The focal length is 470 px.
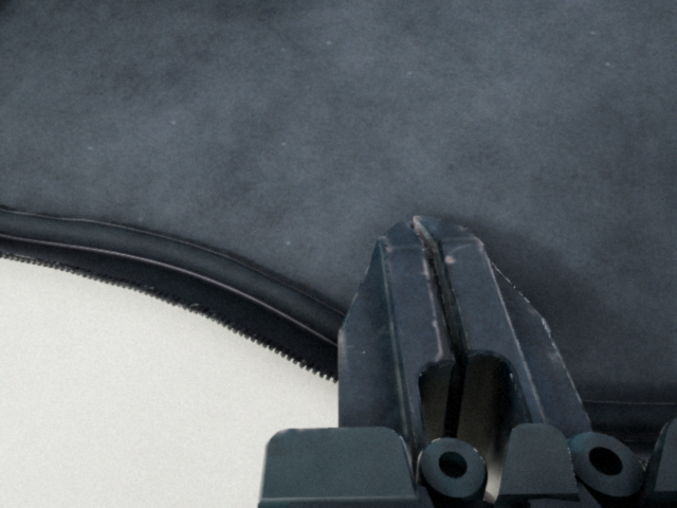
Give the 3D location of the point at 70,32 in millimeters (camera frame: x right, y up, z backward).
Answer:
(-85, 70, -148)

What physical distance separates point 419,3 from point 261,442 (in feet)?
0.438

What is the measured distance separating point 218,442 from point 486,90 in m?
0.119

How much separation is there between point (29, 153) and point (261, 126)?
6.8 cm

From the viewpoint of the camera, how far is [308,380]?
0.383 ft

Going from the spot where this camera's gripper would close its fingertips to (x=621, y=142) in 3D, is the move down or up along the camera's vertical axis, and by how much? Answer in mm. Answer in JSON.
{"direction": "up", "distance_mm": 24}

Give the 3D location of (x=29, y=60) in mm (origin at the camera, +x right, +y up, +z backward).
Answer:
(-96, 60, -145)

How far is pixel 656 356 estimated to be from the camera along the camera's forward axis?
0.111 metres

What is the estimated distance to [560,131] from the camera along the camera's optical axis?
0.129 metres

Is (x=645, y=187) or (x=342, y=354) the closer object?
(x=342, y=354)

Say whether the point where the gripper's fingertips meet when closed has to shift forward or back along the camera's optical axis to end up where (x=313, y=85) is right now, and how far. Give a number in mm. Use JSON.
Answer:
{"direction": "forward", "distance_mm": 29}

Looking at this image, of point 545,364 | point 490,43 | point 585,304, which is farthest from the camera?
point 490,43

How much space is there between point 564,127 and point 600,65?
0.024 meters

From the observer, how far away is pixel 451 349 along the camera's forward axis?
0.199ft

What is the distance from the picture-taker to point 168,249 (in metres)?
0.120

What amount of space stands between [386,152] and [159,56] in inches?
3.02

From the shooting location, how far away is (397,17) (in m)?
0.143

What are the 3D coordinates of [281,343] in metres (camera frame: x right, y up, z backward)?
(-0.013, -0.021, -0.110)

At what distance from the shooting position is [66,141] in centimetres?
13.6

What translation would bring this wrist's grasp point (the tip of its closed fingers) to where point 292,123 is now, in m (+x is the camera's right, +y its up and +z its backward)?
(-0.030, 0.032, -0.025)

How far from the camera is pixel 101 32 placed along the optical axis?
0.148m

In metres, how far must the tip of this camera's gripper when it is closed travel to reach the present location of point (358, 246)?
0.018

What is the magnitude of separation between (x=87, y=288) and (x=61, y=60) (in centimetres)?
7.3

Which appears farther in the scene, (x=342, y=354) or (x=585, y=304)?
(x=585, y=304)

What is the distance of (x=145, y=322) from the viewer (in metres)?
0.123

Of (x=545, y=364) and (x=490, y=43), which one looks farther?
(x=490, y=43)

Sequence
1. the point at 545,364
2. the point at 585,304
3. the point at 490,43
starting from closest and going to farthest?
the point at 545,364 → the point at 585,304 → the point at 490,43
